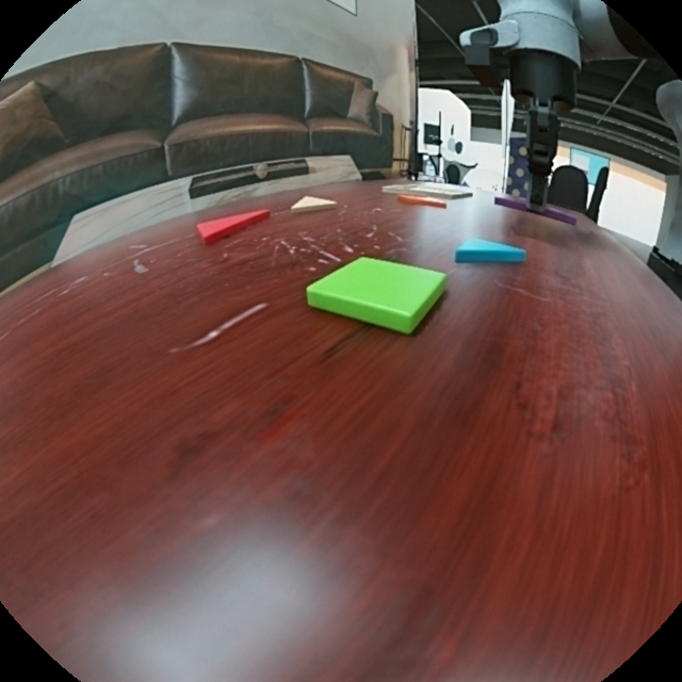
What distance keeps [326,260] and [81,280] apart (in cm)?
25.5

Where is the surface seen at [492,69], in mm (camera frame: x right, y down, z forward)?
(154, -276, 181)

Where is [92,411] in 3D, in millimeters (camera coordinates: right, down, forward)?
(-88, 25, 76)

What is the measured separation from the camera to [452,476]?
60mm

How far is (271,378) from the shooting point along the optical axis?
92mm

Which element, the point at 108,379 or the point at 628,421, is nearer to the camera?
the point at 628,421

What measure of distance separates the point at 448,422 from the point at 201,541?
0.07m

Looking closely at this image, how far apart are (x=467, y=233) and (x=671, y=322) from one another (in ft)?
0.67

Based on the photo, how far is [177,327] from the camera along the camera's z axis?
0.400 ft

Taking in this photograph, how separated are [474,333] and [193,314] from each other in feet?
0.42

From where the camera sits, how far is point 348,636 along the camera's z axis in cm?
3.3

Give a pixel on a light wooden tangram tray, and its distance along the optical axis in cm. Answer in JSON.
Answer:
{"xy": [401, 190], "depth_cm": 55.4}

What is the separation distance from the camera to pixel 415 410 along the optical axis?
0.08 metres

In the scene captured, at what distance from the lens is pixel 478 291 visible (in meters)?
0.14

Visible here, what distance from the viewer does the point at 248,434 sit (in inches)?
2.89

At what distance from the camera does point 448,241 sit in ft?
0.75

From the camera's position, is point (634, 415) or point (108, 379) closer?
point (634, 415)

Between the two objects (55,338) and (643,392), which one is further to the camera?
(55,338)
